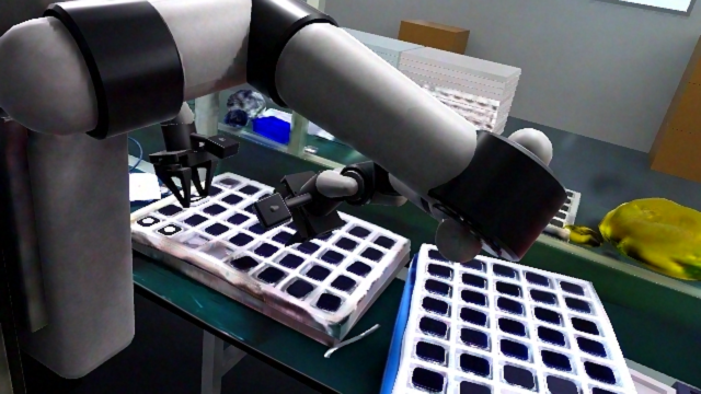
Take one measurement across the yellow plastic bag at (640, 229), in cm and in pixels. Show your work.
Physical size ≈ 15.9 cm
Opposite edges: (630, 259), (651, 198)
Size in pixels = sqrt((651 - 630)^2 + (259 - 198)^2) = 65 px
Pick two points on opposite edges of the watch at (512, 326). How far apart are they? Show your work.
Physical size ≈ 4.5 cm
Opposite edges: (497, 323), (525, 330)
Size in pixels = sqrt((525 - 497)^2 + (330 - 323)^2) = 29 px
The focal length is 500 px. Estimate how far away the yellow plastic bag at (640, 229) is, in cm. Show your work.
Depth = focal length * physical size / size in pixels = 500 * 15.9 / 65 = 122.3 cm
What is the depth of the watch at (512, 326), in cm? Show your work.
Depth = focal length * physical size / size in pixels = 500 * 4.5 / 29 = 77.6 cm
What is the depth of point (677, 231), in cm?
117.9
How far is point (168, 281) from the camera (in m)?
0.893
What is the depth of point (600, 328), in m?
0.842
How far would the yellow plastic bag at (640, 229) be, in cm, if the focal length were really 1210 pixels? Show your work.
Depth = focal length * physical size / size in pixels = 1210 * 15.9 / 65 = 296.0 cm
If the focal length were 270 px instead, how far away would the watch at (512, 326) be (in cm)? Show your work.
Depth = focal length * physical size / size in pixels = 270 * 4.5 / 29 = 41.9 cm
